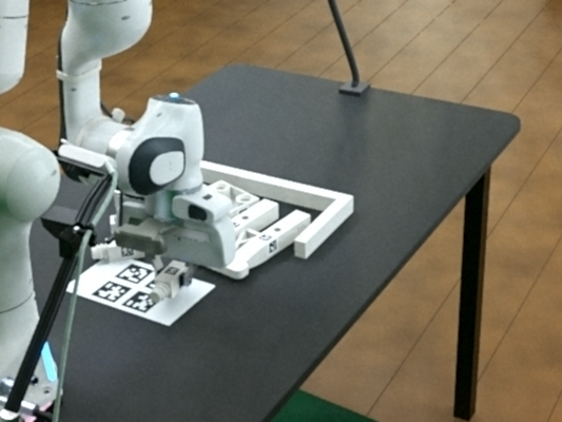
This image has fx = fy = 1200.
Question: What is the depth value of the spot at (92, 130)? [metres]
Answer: It's 1.74 meters away.

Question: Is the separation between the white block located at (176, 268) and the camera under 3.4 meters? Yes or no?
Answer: Yes.

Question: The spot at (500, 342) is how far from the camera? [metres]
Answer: The spot at (500, 342) sits about 3.02 meters away.

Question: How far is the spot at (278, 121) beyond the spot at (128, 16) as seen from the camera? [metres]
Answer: It's 0.87 meters deeper.

